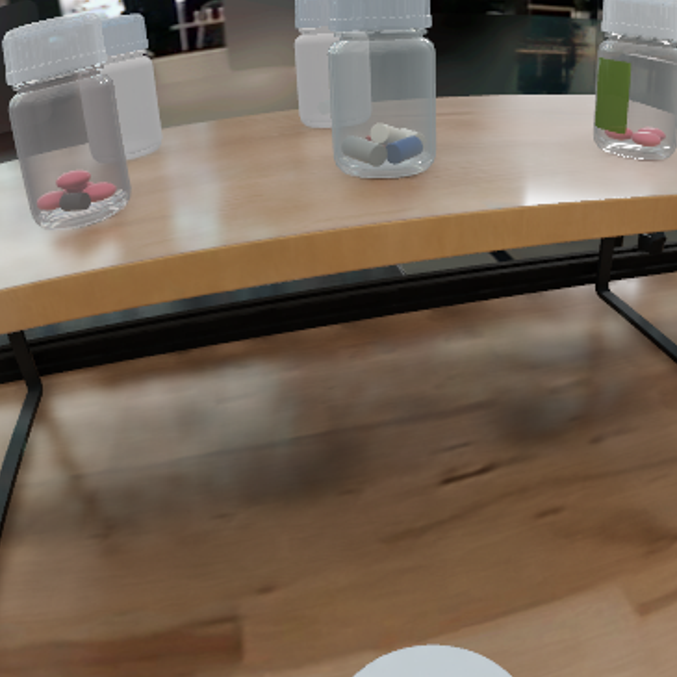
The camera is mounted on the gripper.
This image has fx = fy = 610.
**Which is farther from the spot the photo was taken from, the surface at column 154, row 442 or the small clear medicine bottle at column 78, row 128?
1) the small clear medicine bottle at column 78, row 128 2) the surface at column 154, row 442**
2

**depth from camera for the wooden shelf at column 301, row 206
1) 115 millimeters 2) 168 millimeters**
2

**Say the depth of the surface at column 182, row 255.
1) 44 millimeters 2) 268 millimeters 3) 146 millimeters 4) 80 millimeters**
3

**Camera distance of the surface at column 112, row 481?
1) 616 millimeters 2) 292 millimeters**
2

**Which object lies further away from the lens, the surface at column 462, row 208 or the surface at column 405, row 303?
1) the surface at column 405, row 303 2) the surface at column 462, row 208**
1

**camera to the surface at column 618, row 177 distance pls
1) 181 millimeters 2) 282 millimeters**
1

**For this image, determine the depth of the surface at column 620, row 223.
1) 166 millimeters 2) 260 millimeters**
1

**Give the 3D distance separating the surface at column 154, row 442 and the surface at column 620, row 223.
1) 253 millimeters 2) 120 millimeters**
1

